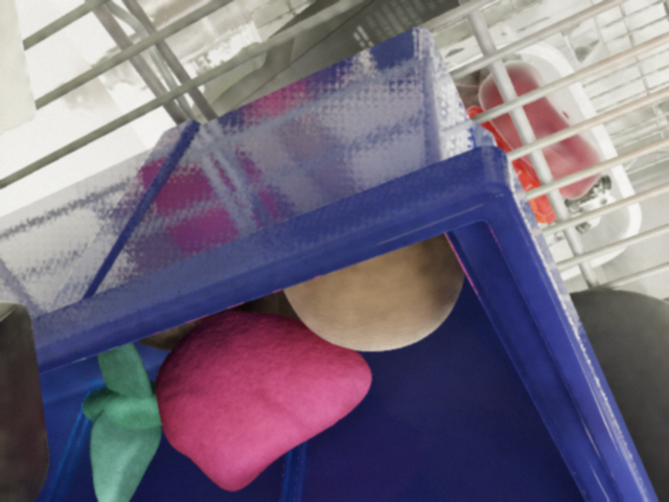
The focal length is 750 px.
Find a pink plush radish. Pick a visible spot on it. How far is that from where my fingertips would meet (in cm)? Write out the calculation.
Where the fingertips would meet: at (414, 347), depth ≈ 9.3 cm
Pink plush radish: at (249, 407), depth ≈ 24.4 cm
Forward = object depth − fingertip depth = 24.4 − 9.3 = 15.1 cm
Right of the fingertips ≈ -3.8 cm
Down from the fingertips ≈ 3.9 cm
Total distance = √(forward² + right² + down²) = √(15.1² + (-3.8)² + 3.9²) = 16.1 cm
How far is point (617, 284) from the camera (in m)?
0.317
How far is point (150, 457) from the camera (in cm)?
28.3
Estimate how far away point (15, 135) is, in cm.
115.7
